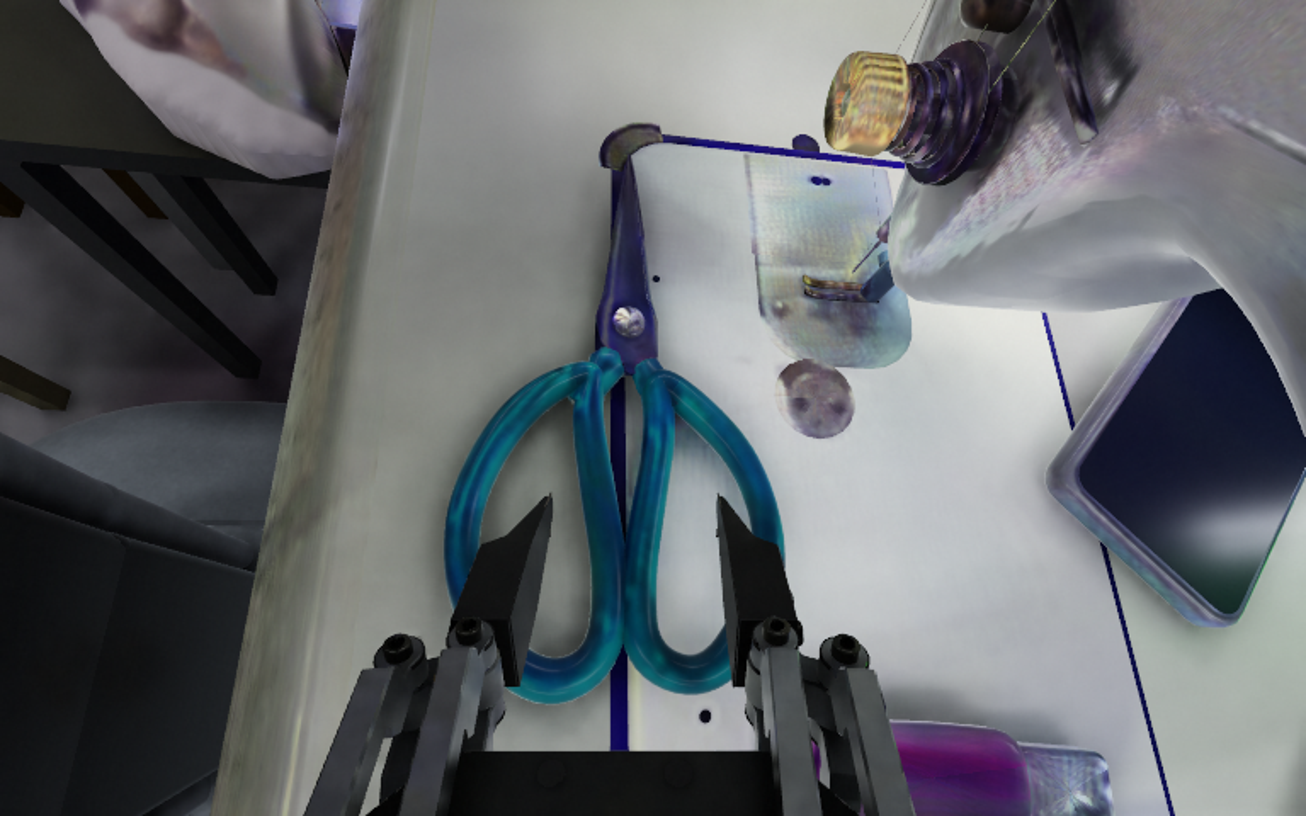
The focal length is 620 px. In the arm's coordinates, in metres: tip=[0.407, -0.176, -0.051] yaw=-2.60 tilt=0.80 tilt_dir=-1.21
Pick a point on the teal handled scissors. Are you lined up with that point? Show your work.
Teal handled scissors: at (635, 334)
Going straight down, the gripper lands at: (623, 510)
Offset right in the image ≈ 0.002 m
Offset up in the image ≈ 0.061 m
Image right, in the arm's axes = (cos(yaw), sin(yaw)) = (cos(-2.60), sin(-2.60)) = (-0.857, -0.516)
Image up, in the arm's axes = (-sin(yaw), cos(yaw)) = (0.516, -0.857)
Move = offset right · image right + offset up · image up = 0.002 · (-0.857, -0.516) + 0.061 · (0.516, -0.857) = (0.030, -0.053) m
New position = tip + move = (0.407, -0.176) + (0.030, -0.053) = (0.437, -0.229) m
Length of the move = √(0.030² + (-0.053)²) = 0.061 m
Lined up (within 0.02 m)? 0.061 ≥ 0.02, so no
